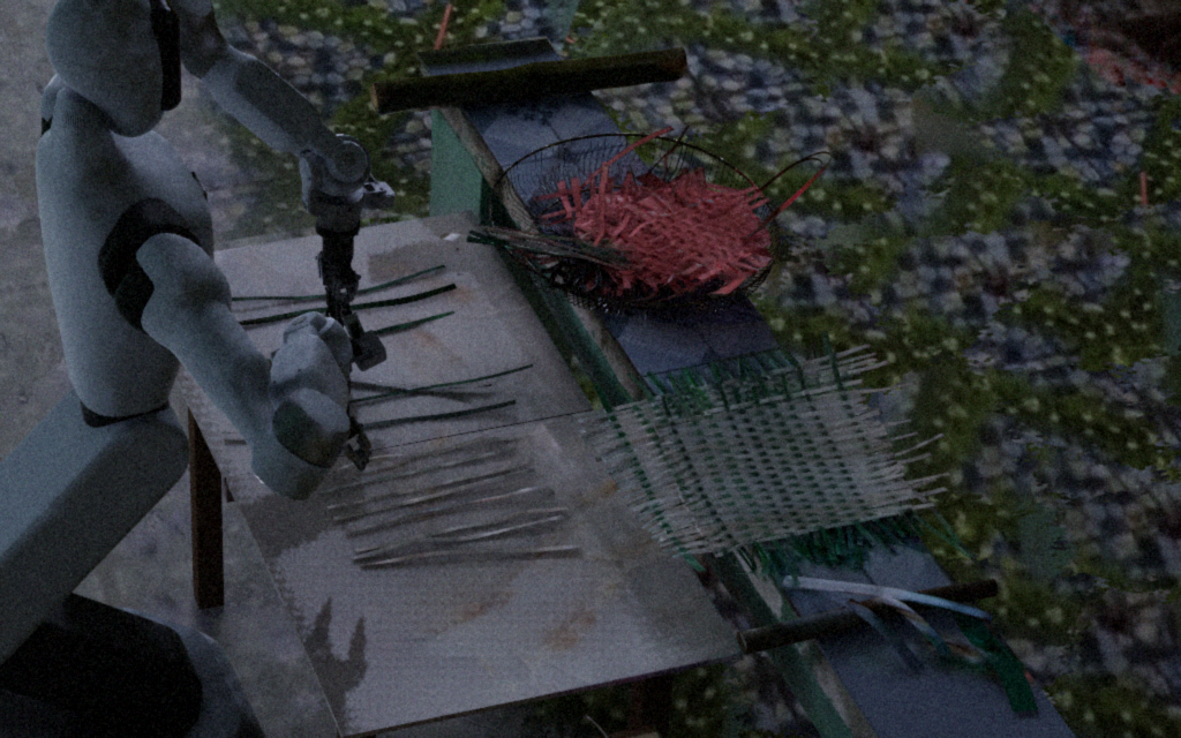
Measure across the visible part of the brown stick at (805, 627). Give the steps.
Physical span ≈ 17.4 cm
Opposite edges: (738, 644), (857, 615)
Apparent span = sqrt((857 - 738)^2 + (644 - 615)^2) = 122 px
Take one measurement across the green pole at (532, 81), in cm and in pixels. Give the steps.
Physical span ≈ 55.9 cm
Opposite edges: (371, 100), (687, 63)
Apparent span = sqrt((687 - 371)^2 + (100 - 63)^2) = 318 px
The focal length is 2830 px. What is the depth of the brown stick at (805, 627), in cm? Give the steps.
Depth = focal length * physical span / apparent span = 2830 * 17.4 / 122 = 403.6 cm
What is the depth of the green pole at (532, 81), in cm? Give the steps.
Depth = focal length * physical span / apparent span = 2830 * 55.9 / 318 = 497.5 cm
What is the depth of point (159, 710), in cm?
431.3
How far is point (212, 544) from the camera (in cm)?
488.6
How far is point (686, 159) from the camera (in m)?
6.105
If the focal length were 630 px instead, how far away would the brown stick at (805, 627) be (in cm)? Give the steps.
Depth = focal length * physical span / apparent span = 630 * 17.4 / 122 = 89.9 cm
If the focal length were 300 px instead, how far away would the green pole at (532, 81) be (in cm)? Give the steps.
Depth = focal length * physical span / apparent span = 300 * 55.9 / 318 = 52.7 cm
